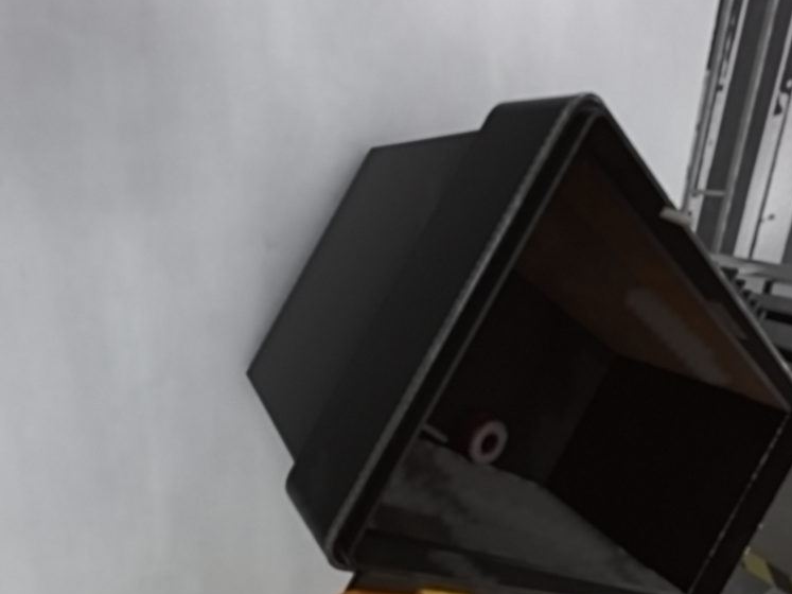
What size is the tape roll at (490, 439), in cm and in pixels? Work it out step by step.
Real size ≈ 3.9 cm
Opposite edges: (466, 459), (494, 417)
Apparent size = √((494 - 466)² + (459 - 417)²) = 50 px
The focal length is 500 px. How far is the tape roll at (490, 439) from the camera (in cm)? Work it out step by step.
Distance = focal length · real size / apparent size = 500 · 3.9 / 50 = 39.0 cm
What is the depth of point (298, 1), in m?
0.246
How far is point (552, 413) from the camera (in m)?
0.445
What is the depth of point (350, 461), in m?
0.163
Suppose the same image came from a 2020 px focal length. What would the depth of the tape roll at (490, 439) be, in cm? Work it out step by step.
Distance = focal length · real size / apparent size = 2020 · 3.9 / 50 = 157.6 cm
